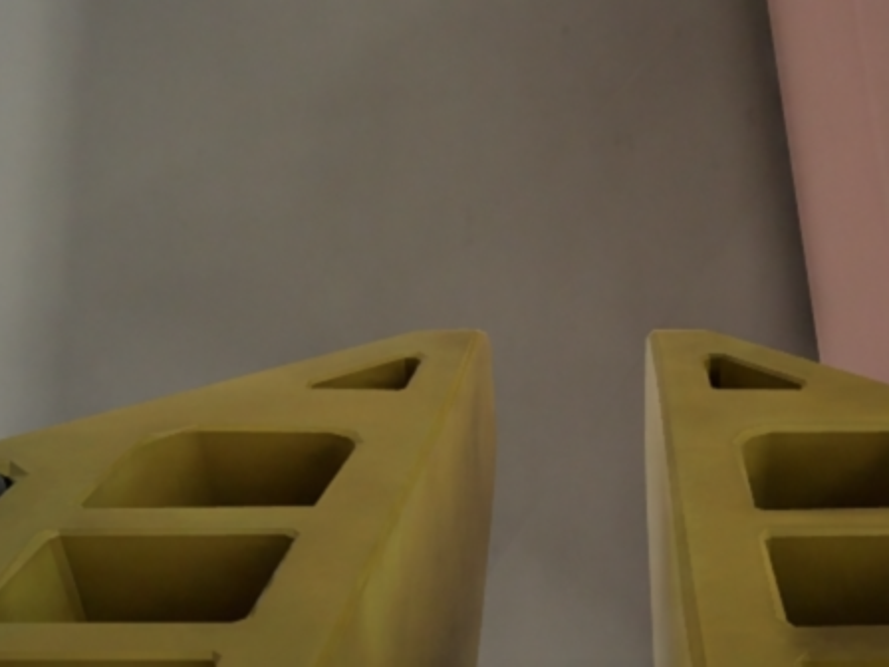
Checking: how far is the surface at (594, 538) from my camera right now, in cm? Roughly is fine. Don't use digits.
Answer:
twenty centimetres
What about the surface at (447, 231), within 22 centimetres of the jaw tips? (yes/no)
Answer:
yes
Is my end effector aligned on the surface at (594, 538) inside 4 centimetres? (yes/no)
Answer:
no
